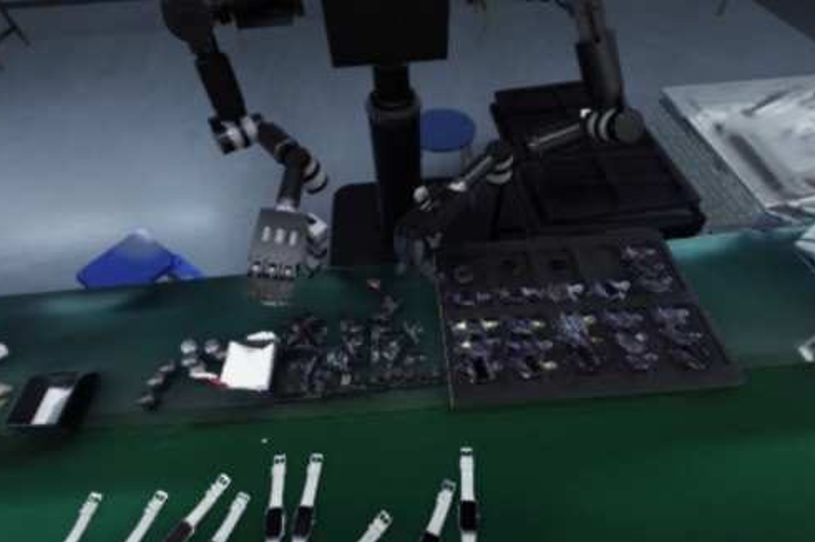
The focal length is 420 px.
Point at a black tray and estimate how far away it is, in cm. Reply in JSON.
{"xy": [593, 252], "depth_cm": 107.6}
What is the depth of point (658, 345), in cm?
90.8
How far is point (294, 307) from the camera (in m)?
1.026
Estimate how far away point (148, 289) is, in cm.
108.0
